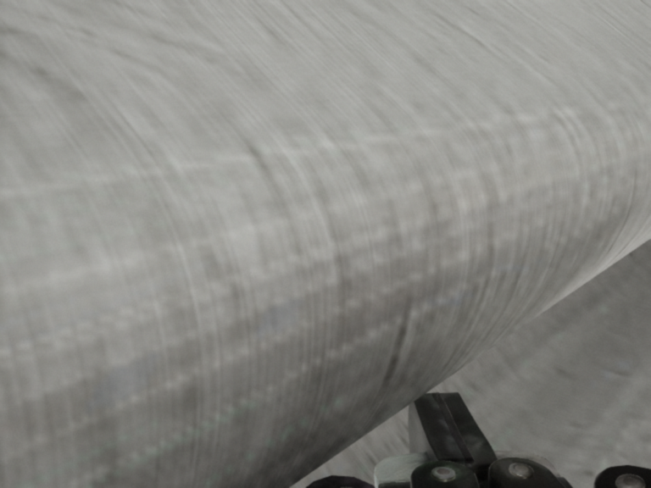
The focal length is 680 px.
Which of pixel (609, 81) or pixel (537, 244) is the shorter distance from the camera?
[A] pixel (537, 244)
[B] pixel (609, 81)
[A]
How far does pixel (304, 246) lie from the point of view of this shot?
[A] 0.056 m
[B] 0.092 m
[B]
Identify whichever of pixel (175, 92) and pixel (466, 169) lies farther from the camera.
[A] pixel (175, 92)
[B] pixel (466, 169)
[B]
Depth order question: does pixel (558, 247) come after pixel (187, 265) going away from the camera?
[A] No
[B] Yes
[B]
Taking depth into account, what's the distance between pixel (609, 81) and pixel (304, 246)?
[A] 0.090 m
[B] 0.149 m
[B]
